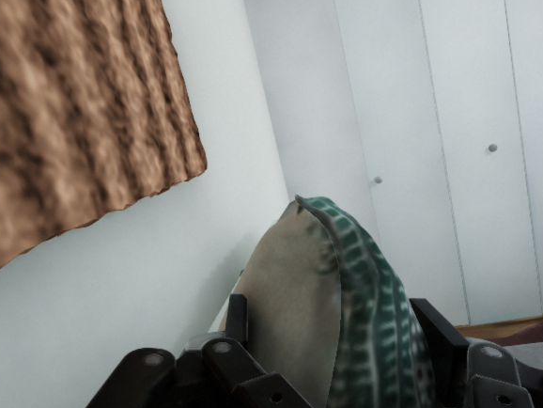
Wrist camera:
Measured in 3D, the distance from pixel (349, 222) to pixel (124, 246) is twenty-four inches.
The distance between the lens and pixel (124, 246) is twenty-seven inches.
The depth of pixel (287, 250) is five inches.
From pixel (180, 306) to pixel (84, 195) it is fourteen inches.
The distance separating pixel (49, 99) and pixel (287, 250) is roughly twenty-one inches.
The camera sees pixel (49, 99) at a depth of twenty-one inches.
